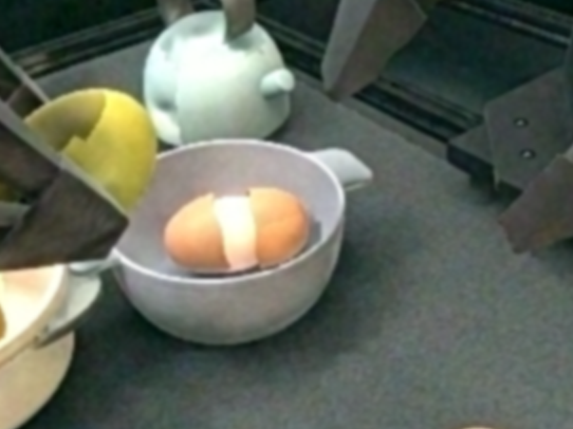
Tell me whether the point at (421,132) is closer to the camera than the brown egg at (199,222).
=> Nope
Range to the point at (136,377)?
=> Approximately 381 mm
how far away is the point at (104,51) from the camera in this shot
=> Approximately 674 mm
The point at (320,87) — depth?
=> Approximately 604 mm
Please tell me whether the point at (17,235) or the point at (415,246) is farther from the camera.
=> The point at (415,246)
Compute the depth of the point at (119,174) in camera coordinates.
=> Approximately 197 mm
